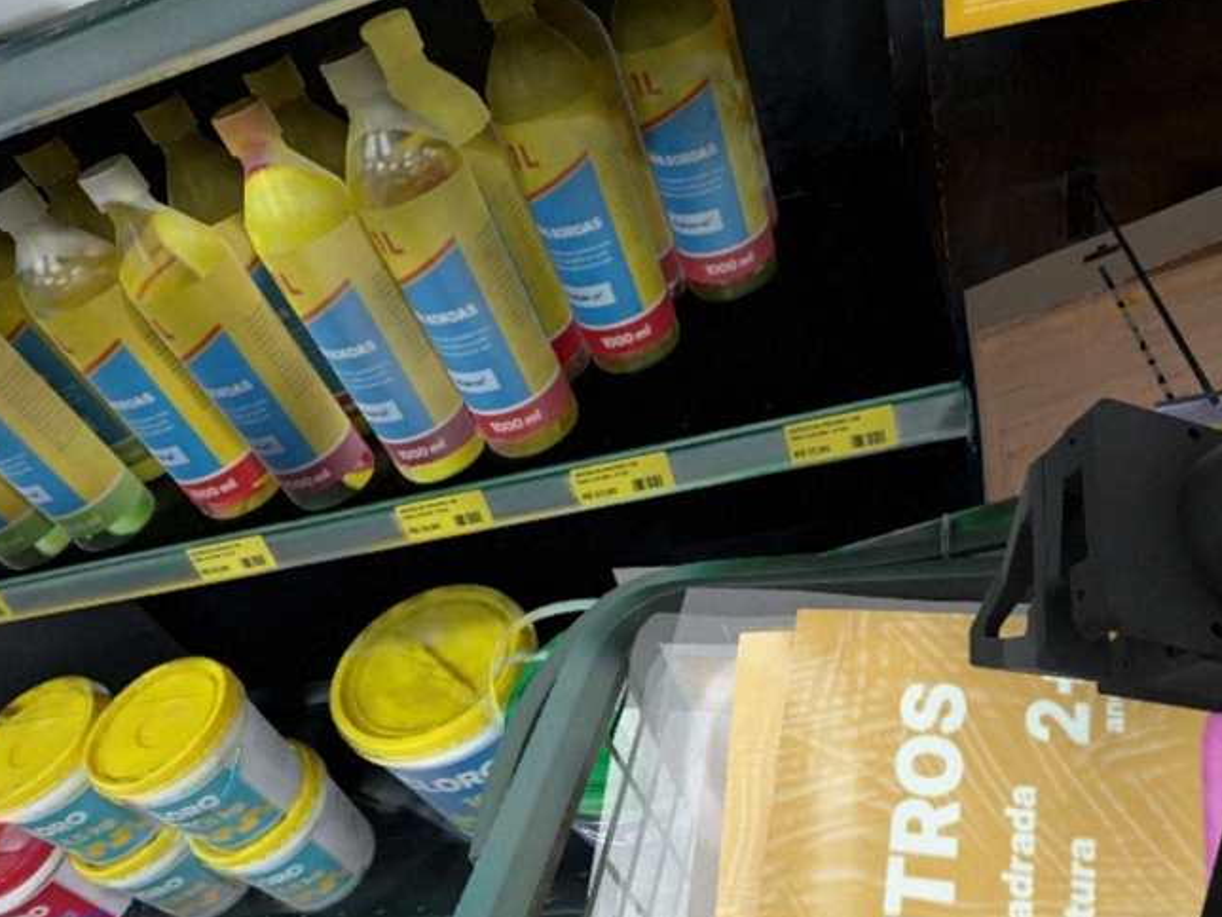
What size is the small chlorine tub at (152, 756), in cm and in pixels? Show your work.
Real size ~ 25.2 cm
Edge pixels: (129, 687), (254, 843)
Apparent size = sqrt((254 - 129)**2 + (843 - 687)**2) = 200 px
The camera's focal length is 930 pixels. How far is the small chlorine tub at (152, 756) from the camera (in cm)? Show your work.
Distance from the camera = focal length * real size / apparent size = 930 * 25.2 / 200 = 117.2 cm
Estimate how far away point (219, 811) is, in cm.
113.5
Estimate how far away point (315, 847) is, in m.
1.258
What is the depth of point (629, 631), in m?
0.466
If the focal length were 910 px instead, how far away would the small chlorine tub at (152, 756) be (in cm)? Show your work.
Distance from the camera = focal length * real size / apparent size = 910 * 25.2 / 200 = 114.7 cm
